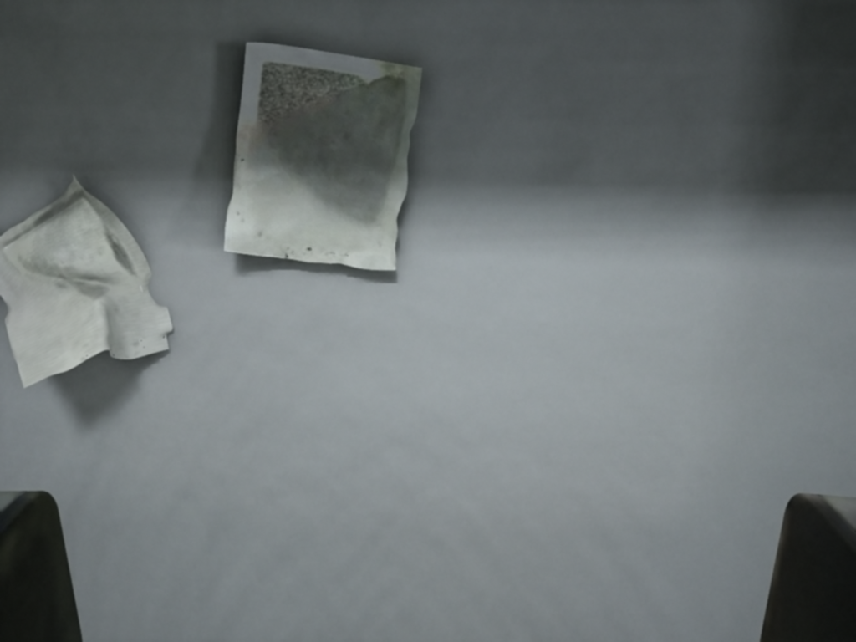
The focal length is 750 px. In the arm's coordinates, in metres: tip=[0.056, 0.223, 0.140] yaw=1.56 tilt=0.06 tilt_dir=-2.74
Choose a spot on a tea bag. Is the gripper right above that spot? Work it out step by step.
Tea bag: at (351, 119)
Where the gripper would land: (436, 237)
Offset right in the image ~ -0.031 m
Offset up in the image ~ 0.045 m
Image right, in the arm's axes = (cos(yaw), sin(yaw)) = (cos(1.56), sin(1.56)) = (0.011, 1.000)
Image up, in the arm's axes = (-sin(yaw), cos(yaw)) = (-1.000, 0.011)
Move = offset right * image right + offset up * image up = -0.031 * (0.011, 1.000) + 0.045 * (-1.000, 0.011) = (-0.045, -0.031) m
Goal = tip + move = (0.056, 0.223) + (-0.045, -0.031) = (0.011, 0.192) m
Distance to move = sqrt((-0.045)**2 + (-0.031)**2) = 0.055 m
Lined up (within 0.02 m)? 0.055 >= 0.02, so no
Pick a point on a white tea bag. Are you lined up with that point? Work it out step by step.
White tea bag: at (51, 255)
Where the gripper would land: (436, 237)
Offset right in the image ~ -0.145 m
Offset up in the image ~ -0.005 m
Image right, in the arm's axes = (cos(yaw), sin(yaw)) = (cos(1.56), sin(1.56)) = (0.011, 1.000)
Image up, in the arm's axes = (-sin(yaw), cos(yaw)) = (-1.000, 0.011)
Move = offset right * image right + offset up * image up = -0.145 * (0.011, 1.000) + (-0.005) * (-1.000, 0.011) = (0.003, -0.145) m
Goal = tip + move = (0.056, 0.223) + (0.003, -0.145) = (0.059, 0.078) m
Distance to move = sqrt(0.003**2 + (-0.145)**2) = 0.145 m
Lined up (within 0.02 m)? 0.145 >= 0.02, so no
